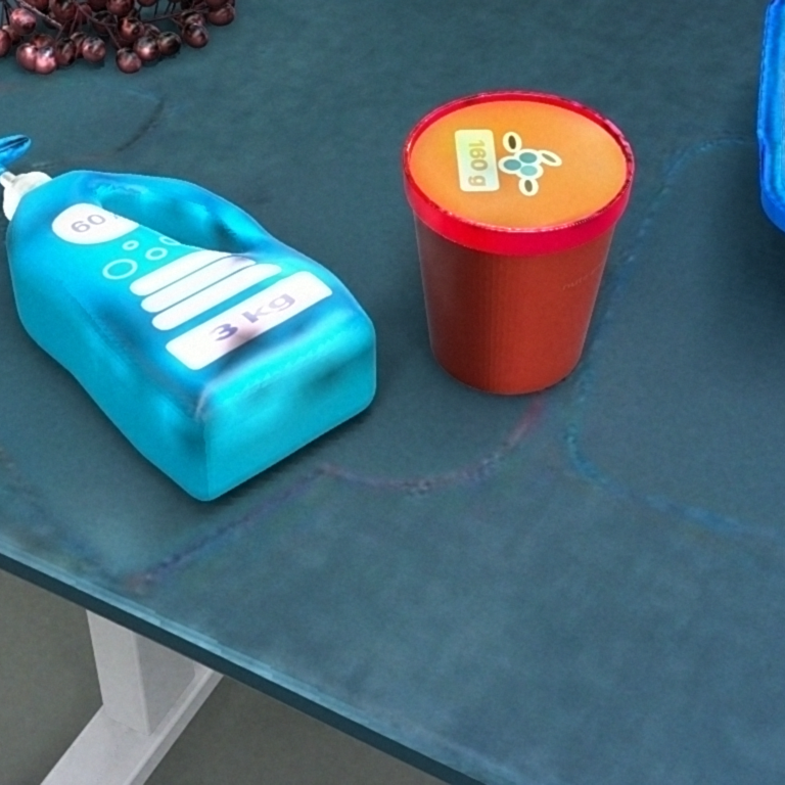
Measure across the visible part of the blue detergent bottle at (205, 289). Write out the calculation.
Actual span ≈ 13.1 cm
Opposite edges: (92, 397), (267, 232)
Span in the image = sqrt((267 - 92)^2 + (397 - 232)^2) = 241 px
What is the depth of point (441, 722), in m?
0.82
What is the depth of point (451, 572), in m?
0.88
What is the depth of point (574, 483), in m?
0.93
